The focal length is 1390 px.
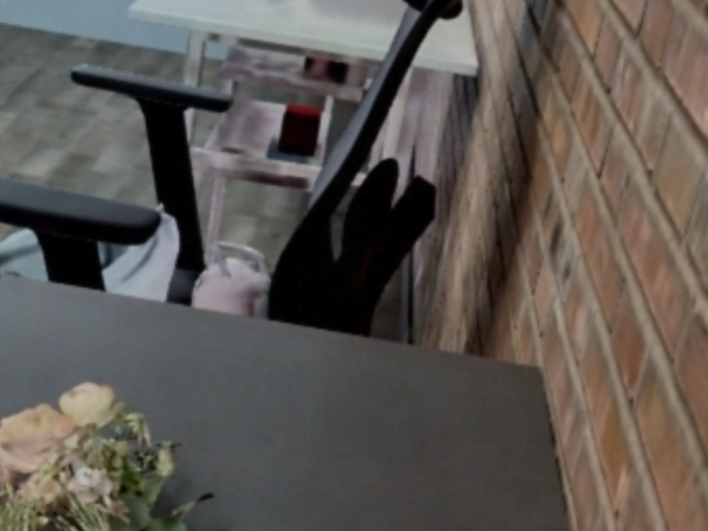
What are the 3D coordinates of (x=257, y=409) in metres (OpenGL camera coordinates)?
(-0.077, -0.114, -1.093)

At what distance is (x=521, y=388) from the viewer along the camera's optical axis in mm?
1214

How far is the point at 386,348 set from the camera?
1.24m

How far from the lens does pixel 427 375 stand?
1.21m

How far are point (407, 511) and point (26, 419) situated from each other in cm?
29.2

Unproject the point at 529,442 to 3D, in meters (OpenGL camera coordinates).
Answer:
(0.141, -0.142, -1.121)

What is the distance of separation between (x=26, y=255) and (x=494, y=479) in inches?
35.22

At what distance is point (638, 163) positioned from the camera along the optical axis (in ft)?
3.38

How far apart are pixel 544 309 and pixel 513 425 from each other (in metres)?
0.19

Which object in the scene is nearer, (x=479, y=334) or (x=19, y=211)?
(x=19, y=211)

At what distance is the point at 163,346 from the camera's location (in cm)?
116.9

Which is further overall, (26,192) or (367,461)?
(26,192)

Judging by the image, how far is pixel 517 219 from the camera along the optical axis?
1.61m

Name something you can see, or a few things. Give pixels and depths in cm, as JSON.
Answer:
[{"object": "chair", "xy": [309, 300], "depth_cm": 169.5}]

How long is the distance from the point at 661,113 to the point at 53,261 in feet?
2.60

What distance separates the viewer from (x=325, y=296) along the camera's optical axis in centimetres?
169.8

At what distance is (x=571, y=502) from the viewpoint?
1034 mm

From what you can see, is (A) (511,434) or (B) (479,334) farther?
(B) (479,334)
